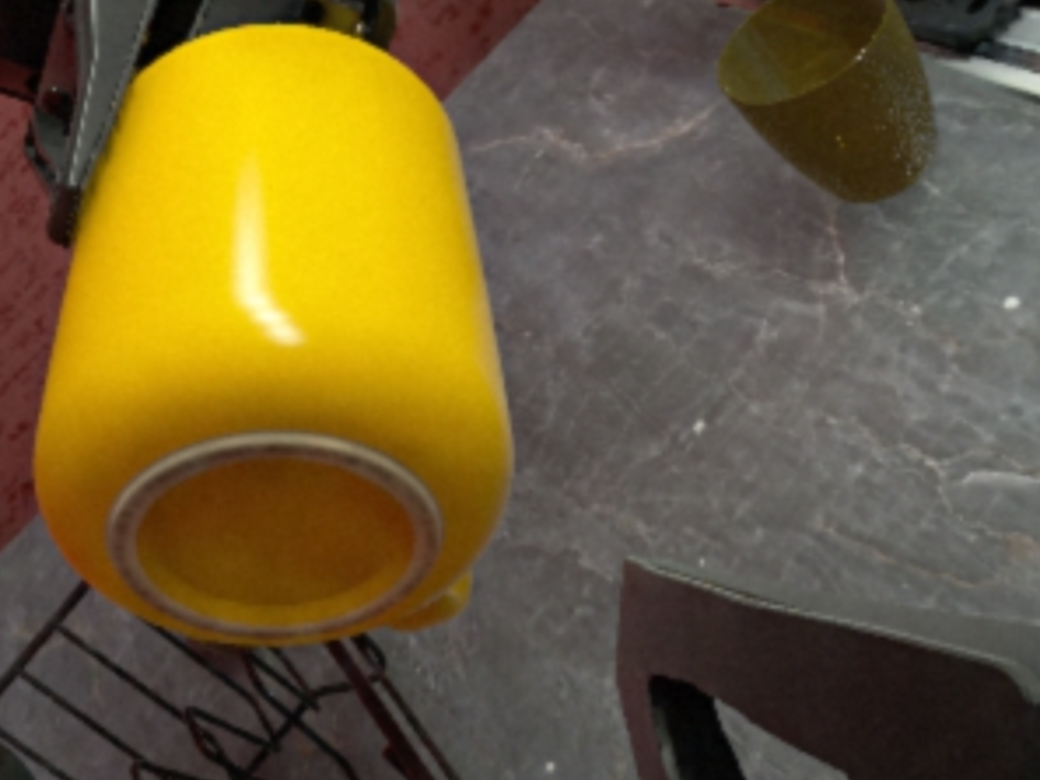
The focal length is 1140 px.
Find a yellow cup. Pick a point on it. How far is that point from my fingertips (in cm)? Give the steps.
Where the fingertips would meet: at (215, 629), depth ~ 12.9 cm
Yellow cup: at (316, 320), depth ~ 16.6 cm
Ahead = object depth - fingertip depth = 16.6 - 12.9 = 3.7 cm
Right of the fingertips ~ 1.0 cm
Down from the fingertips ~ -3.3 cm
Distance = sqrt(ahead**2 + right**2 + down**2) = sqrt(3.7**2 + 1.0**2 + (-3.3)**2) = 5.1 cm
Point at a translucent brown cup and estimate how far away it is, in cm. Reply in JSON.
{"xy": [842, 82], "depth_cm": 43.7}
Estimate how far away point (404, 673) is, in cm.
50.3
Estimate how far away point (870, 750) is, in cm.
6.9
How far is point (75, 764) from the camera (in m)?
0.618
